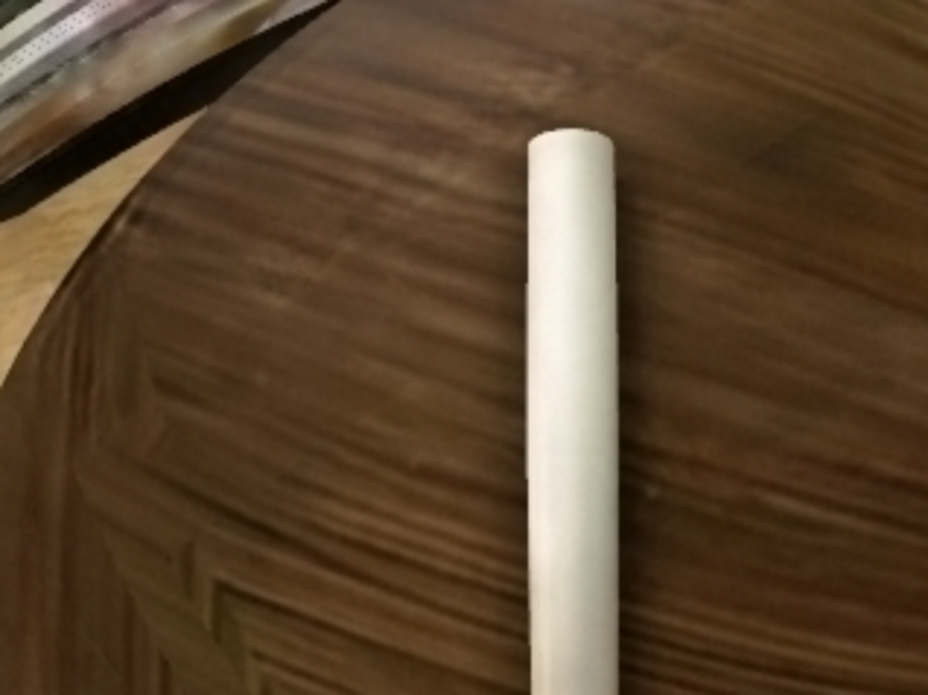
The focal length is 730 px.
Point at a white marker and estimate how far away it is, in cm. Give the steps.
Position in the image: (555, 310)
Edge pixels: (528, 449), (618, 449)
Apparent size = 618 - 528 = 90 px
True size ~ 1.4 cm
Depth = focal length * true size / apparent size = 730 * 1.4 / 90 = 11.4 cm
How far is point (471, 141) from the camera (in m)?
0.125
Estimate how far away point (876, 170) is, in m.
0.126
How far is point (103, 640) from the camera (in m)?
0.117
